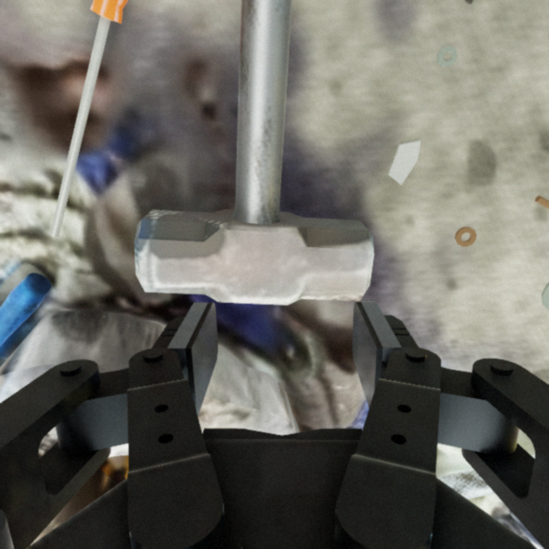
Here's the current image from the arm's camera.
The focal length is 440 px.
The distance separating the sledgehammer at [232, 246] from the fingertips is 6.7 centimetres.
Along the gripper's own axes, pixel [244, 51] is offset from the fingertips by 1.8 centimetres left, 9.8 centimetres up and 7.1 centimetres forward.
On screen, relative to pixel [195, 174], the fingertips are lower.
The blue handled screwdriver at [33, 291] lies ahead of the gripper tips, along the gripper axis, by 9.1 centimetres.
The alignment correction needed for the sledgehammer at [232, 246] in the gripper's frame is 2.5 centimetres left and 1.5 centimetres up.
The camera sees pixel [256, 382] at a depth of 25.7 centimetres.
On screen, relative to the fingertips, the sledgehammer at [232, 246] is higher.
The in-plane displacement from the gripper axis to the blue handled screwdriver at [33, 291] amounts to 14.1 centimetres left and 2.0 centimetres down.
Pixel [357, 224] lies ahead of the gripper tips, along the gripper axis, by 8.4 centimetres.
